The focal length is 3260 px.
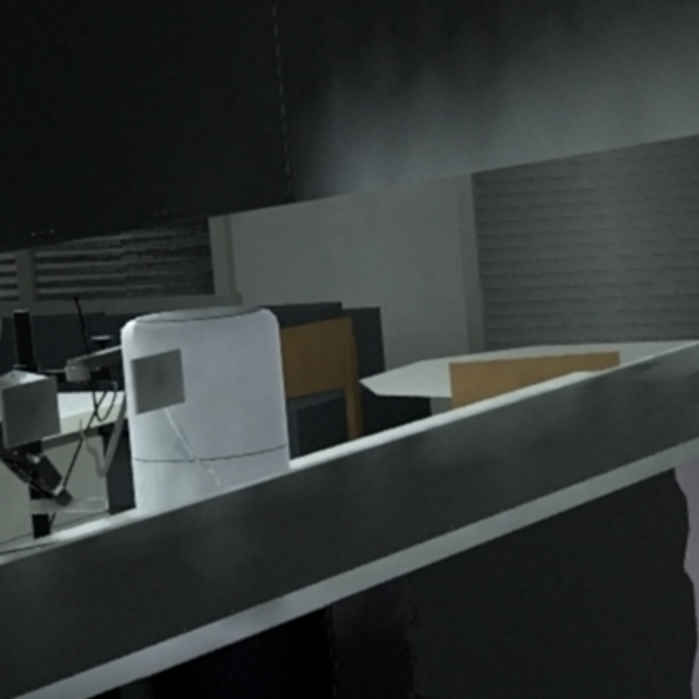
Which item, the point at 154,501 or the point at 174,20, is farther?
the point at 154,501

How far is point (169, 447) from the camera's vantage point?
4.43 meters

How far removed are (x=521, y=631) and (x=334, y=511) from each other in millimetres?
614

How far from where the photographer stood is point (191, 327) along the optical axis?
4410mm

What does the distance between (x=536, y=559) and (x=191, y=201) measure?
112.0 cm

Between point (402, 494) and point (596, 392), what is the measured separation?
68.9cm

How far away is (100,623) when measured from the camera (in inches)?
155.41

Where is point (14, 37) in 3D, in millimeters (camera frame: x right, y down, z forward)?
(-394, -367, 3820)

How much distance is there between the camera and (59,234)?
12.761 ft

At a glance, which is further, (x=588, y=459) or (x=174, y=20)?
(x=588, y=459)

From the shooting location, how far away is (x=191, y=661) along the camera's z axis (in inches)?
162.59

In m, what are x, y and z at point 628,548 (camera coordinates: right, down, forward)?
(0.454, 0.324, 5.333)

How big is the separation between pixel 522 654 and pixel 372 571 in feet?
1.32

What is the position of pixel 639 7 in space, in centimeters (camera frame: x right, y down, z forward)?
(48.2, -56.8, 543.7)

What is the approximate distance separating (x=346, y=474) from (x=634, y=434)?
3.247 ft

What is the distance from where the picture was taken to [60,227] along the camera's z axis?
389.5cm

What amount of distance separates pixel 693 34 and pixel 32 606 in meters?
2.22

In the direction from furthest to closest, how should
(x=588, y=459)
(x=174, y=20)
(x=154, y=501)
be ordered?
(x=588, y=459), (x=154, y=501), (x=174, y=20)

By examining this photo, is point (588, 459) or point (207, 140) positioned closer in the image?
point (207, 140)

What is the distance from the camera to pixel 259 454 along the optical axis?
444.7 centimetres

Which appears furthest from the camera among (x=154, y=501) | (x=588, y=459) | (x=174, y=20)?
(x=588, y=459)

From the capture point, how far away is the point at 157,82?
4.10m

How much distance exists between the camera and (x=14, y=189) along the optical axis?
12.502 ft
